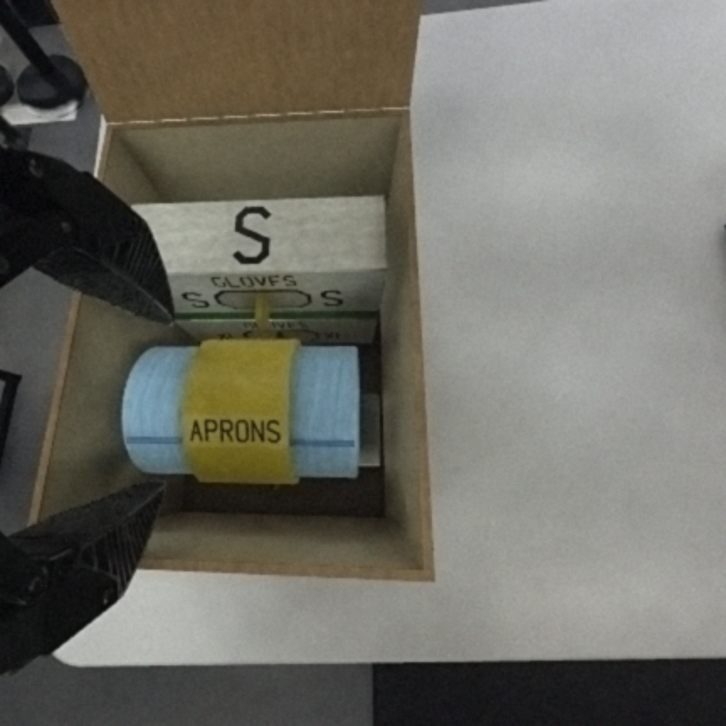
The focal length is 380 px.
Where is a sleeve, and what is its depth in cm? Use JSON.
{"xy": [252, 432], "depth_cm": 16.9}
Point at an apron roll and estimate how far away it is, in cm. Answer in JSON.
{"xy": [330, 456], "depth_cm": 17.5}
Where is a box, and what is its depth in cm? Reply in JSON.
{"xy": [330, 259], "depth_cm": 19.4}
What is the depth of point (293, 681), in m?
0.935
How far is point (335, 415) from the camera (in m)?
0.170
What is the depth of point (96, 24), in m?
0.177
